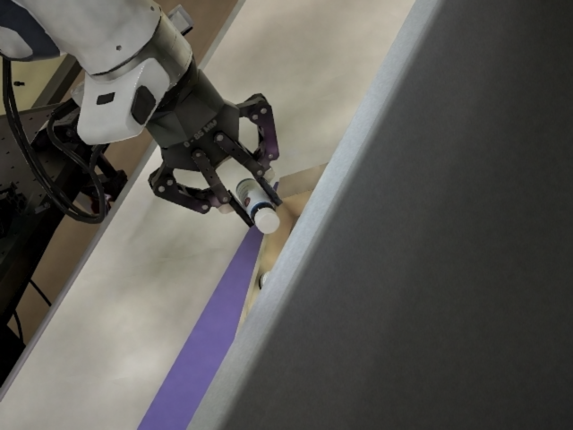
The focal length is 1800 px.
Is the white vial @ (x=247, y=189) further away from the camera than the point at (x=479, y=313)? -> Yes.
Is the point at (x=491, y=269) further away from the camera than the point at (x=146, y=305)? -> No.
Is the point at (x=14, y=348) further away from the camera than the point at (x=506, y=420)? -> Yes.
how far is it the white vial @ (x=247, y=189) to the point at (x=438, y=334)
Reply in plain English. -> As the crow flies, the white vial @ (x=247, y=189) to the point at (x=438, y=334) is 61.7 cm.
